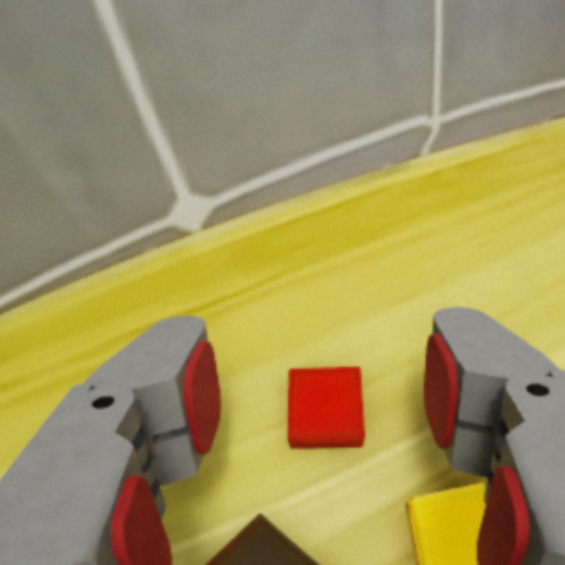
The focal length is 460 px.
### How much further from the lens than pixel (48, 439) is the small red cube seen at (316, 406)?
3.1 inches.

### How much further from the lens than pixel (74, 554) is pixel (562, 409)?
1.0 inches.

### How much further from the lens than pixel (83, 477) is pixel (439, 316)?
2.6 inches.

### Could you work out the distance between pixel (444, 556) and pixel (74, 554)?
4.7 inches.

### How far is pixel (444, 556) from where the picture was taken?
5.0 inches.

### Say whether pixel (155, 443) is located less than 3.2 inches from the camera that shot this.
No.

